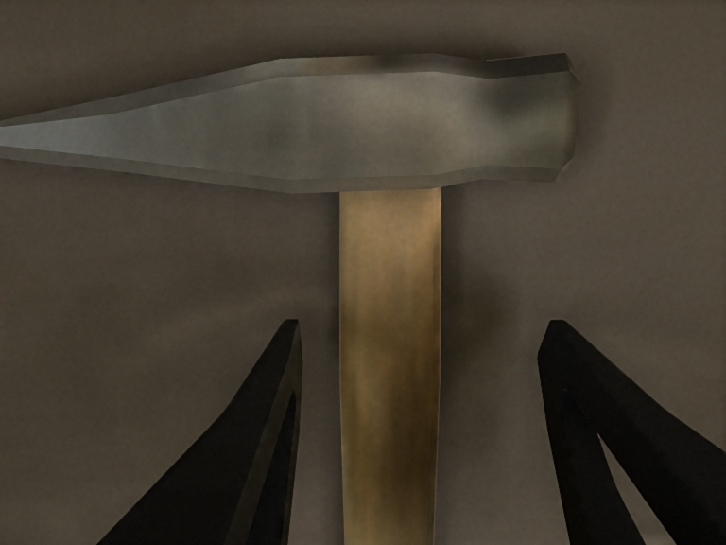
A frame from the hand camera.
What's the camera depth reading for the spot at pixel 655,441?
about 7.8cm
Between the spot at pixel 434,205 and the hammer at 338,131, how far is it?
about 2.7cm
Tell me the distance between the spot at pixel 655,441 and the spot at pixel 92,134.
about 11.0cm
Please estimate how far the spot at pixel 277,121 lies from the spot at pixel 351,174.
about 1.7cm
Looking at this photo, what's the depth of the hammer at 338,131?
about 9.8cm
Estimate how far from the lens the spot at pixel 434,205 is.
about 11.3cm
